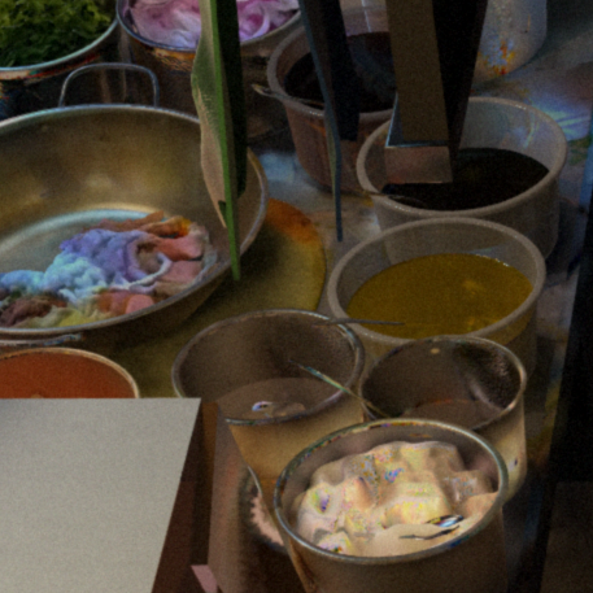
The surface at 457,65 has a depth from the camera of 3.94 m.
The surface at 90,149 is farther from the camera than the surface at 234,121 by 0.78 m.
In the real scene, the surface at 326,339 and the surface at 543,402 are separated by 0.19 m, point to point.
